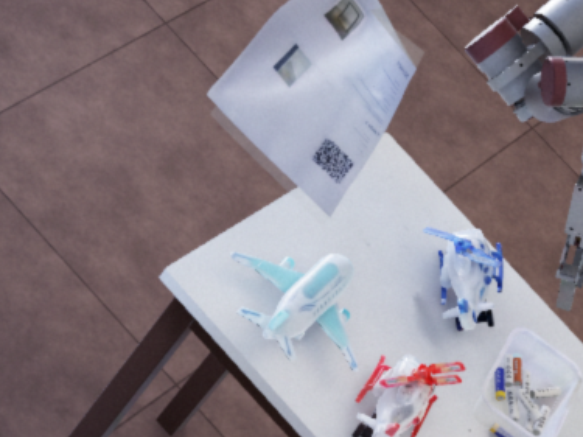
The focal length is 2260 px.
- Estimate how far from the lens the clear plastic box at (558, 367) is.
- It's roughly 10.6 ft from the lens.
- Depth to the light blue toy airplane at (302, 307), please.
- The light blue toy airplane at (302, 307) sits about 9.9 ft away.
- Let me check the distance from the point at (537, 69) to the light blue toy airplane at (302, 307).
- Close to 1.6 ft.
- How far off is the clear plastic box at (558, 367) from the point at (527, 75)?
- Looks like 1.4 ft.
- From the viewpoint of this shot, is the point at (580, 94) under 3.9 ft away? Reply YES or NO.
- NO
